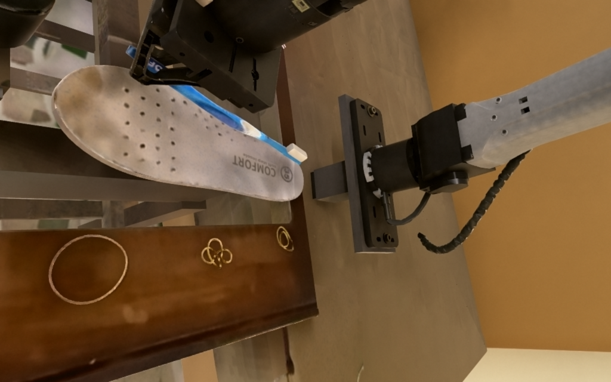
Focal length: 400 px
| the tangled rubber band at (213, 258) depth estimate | 32 cm |
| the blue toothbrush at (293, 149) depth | 36 cm |
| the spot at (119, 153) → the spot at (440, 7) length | 100 cm |
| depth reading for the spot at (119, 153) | 28 cm |
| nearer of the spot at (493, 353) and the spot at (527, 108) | The spot at (527, 108) |
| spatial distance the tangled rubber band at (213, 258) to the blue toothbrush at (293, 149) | 12 cm |
